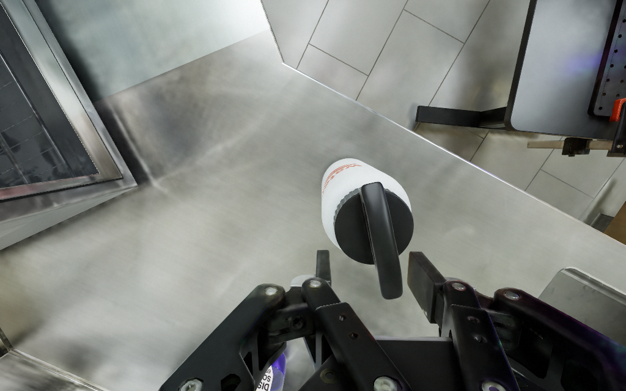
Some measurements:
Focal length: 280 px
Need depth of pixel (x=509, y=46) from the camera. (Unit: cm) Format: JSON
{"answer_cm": 119.6}

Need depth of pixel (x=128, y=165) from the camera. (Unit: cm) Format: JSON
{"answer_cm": 47.7}

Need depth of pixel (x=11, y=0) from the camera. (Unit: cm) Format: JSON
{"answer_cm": 37.2}

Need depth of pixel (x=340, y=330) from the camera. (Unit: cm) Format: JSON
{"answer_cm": 8.5}

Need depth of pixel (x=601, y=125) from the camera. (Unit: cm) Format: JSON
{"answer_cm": 54.6}

